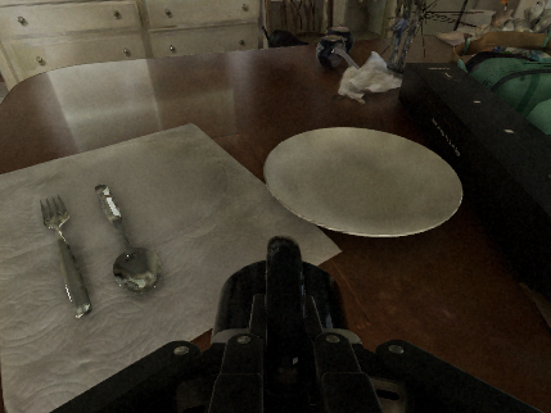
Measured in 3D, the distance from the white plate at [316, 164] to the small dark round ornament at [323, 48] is 17.6 inches.
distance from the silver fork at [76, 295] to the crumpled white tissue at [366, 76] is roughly 24.4 inches
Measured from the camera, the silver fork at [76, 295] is 11.1 inches away.
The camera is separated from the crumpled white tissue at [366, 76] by 26.4 inches.
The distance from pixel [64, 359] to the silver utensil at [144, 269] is 3.5 inches.
